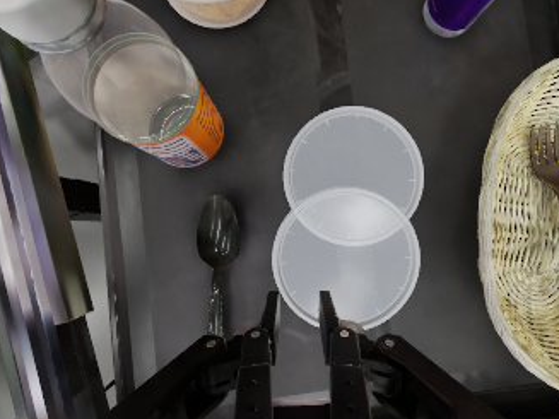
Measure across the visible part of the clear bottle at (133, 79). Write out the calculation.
Physical size ≈ 5.3 cm
Endpoints: (94, 119), (172, 41)
Apparent size = √((172 - 94)² + (119 - 41)²) = 110 px
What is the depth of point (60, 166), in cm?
102.9
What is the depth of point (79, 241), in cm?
101.8
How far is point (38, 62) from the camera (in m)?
1.044
